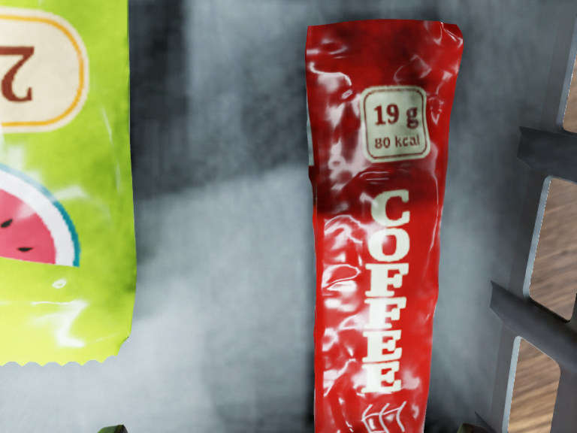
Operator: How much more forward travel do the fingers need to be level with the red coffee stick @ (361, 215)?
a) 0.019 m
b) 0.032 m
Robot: b
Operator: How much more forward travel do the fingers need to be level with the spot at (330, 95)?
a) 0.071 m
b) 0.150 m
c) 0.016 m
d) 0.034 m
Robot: d
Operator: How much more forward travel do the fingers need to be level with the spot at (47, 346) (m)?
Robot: 0.016 m
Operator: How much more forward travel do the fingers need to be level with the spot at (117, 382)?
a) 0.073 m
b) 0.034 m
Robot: b
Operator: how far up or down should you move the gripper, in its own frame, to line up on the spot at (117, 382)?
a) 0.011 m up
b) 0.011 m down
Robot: b
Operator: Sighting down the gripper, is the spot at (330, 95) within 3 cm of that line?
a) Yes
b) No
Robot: b
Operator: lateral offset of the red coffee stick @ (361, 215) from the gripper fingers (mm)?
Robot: 15 mm to the right
